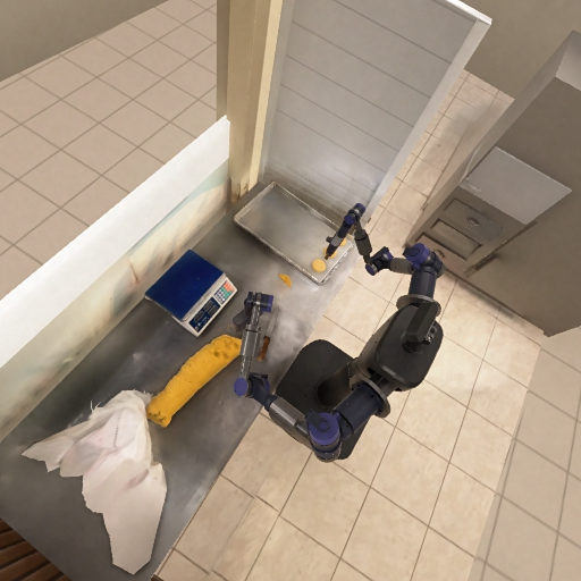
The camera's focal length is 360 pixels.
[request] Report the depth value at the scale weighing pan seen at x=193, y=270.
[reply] 1.80 metres.
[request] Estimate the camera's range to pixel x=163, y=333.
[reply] 1.75 metres.
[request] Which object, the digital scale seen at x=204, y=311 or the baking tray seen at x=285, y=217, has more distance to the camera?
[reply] The baking tray.
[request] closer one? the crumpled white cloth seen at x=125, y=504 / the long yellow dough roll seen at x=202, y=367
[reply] The crumpled white cloth.
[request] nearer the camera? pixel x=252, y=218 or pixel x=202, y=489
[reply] Pixel x=202, y=489.
